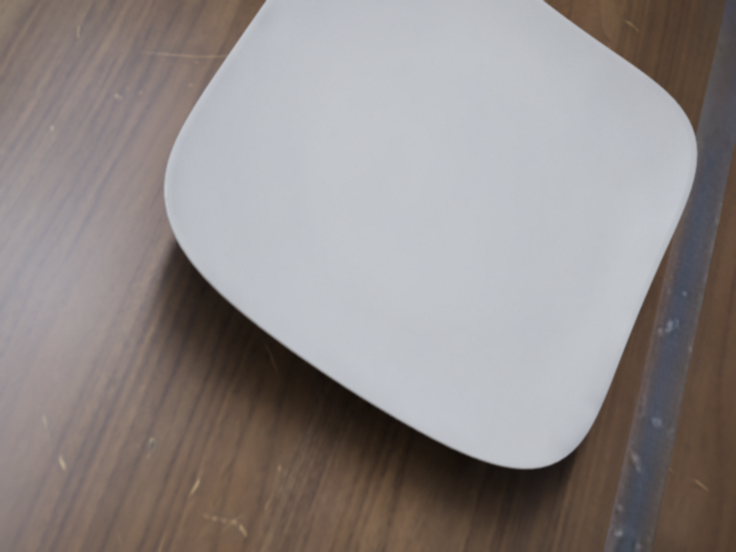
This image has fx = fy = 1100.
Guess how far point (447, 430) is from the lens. 438 millimetres
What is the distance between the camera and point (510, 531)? 482 millimetres
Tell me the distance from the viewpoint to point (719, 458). 528 millimetres
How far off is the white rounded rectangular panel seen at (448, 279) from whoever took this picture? 471 millimetres
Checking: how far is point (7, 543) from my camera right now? 418 millimetres
